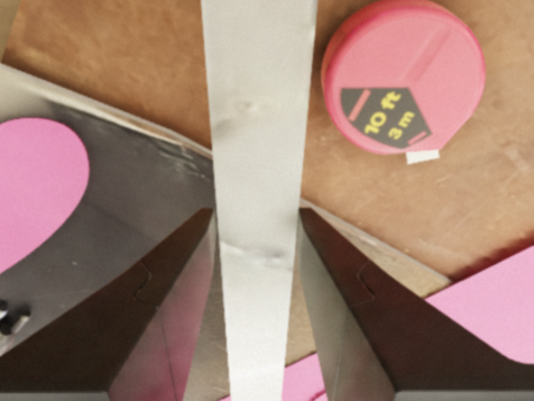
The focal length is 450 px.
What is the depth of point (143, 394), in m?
0.076
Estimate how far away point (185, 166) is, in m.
0.195
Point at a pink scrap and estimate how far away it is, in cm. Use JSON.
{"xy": [42, 184], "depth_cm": 19.9}
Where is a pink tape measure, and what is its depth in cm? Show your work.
Location: (386, 105)
Edges: (351, 142), (449, 11)
Size in pixels = √((449 − 351)² + (142 − 11)²) = 164 px
Physical size ≈ 5.5 cm
Depth = focal length × physical size ÷ size in pixels = 450 × 5.5 ÷ 164 = 15.1 cm
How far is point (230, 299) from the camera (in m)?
0.160
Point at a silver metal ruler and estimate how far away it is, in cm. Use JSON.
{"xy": [269, 106], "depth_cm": 10.9}
